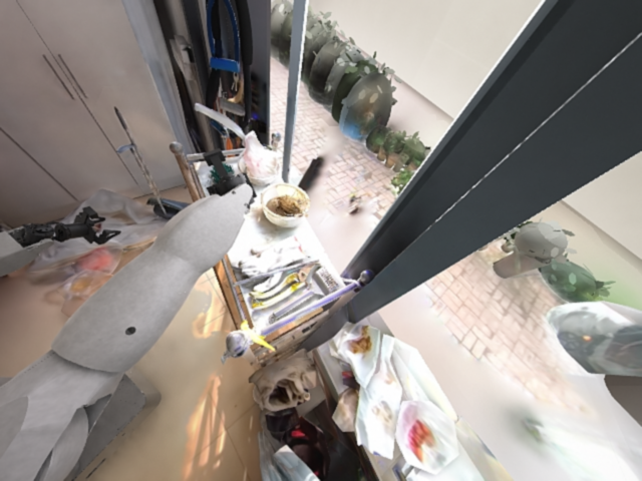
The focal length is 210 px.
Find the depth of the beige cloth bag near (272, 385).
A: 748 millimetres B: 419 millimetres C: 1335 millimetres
A: 748 millimetres
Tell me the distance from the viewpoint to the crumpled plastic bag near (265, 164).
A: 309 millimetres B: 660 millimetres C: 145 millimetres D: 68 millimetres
B: 660 millimetres
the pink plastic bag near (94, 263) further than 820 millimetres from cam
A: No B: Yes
B: Yes
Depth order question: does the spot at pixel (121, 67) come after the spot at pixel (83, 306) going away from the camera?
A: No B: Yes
B: Yes
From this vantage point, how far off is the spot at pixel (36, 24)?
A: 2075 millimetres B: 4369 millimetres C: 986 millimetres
C: 986 millimetres
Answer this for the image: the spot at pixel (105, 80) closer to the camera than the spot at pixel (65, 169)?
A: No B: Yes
B: Yes
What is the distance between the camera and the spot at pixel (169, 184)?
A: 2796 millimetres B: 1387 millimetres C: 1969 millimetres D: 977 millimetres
C: 1969 millimetres
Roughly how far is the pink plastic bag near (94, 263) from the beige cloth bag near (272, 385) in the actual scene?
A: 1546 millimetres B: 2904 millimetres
A: 1546 millimetres
